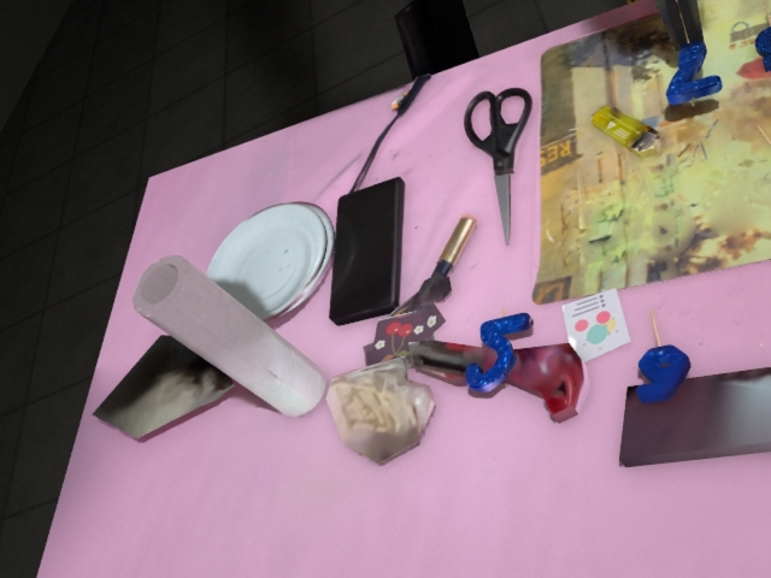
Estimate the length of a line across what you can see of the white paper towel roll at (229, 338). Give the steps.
Real size ≈ 5.8 cm
Endpoints: (212, 364), (249, 310)
Size in the image = √((249 − 212)² + (364 − 310)²) = 65 px
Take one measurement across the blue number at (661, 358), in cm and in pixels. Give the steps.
Real size ≈ 3.6 cm
Endpoints: (643, 355), (691, 365)
Size in the image = √((691 − 643)² + (365 − 355)²) = 49 px
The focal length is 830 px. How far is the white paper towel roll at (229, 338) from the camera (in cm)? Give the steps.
Distance from the camera = focal length × real size ÷ size in the image = 830 × 5.8 ÷ 65 = 74.1 cm
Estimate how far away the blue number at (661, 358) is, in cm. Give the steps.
Distance from the camera = focal length × real size ÷ size in the image = 830 × 3.6 ÷ 49 = 61.0 cm
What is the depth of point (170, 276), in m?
0.70
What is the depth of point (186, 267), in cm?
67.3
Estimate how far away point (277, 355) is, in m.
0.76
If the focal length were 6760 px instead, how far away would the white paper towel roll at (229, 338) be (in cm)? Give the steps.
Distance from the camera = focal length × real size ÷ size in the image = 6760 × 5.8 ÷ 65 = 603.2 cm
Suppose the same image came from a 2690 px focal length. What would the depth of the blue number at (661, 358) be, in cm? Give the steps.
Distance from the camera = focal length × real size ÷ size in the image = 2690 × 3.6 ÷ 49 = 197.6 cm
